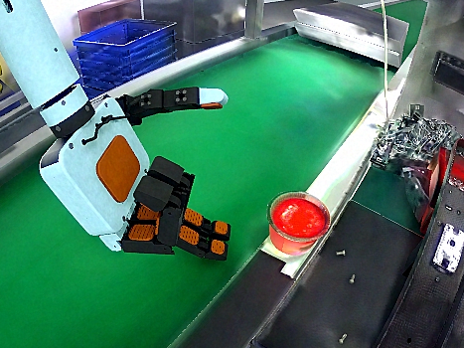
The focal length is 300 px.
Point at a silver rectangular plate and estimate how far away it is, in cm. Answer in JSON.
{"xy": [447, 252], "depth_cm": 30.2}
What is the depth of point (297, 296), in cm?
33.4
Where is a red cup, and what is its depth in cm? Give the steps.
Pixel: (284, 218)
Edge pixels: (272, 242), (317, 198)
Size in pixels = √((317 − 272)² + (242 − 198)²) = 63 px
Actual size ≈ 7.5 cm
Depth = focal length × actual size / size in pixels = 300 × 7.5 / 63 = 35.7 cm
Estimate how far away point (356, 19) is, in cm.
98.0
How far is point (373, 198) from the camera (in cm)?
47.5
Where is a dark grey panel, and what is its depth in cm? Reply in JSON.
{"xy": [423, 311], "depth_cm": 28.4}
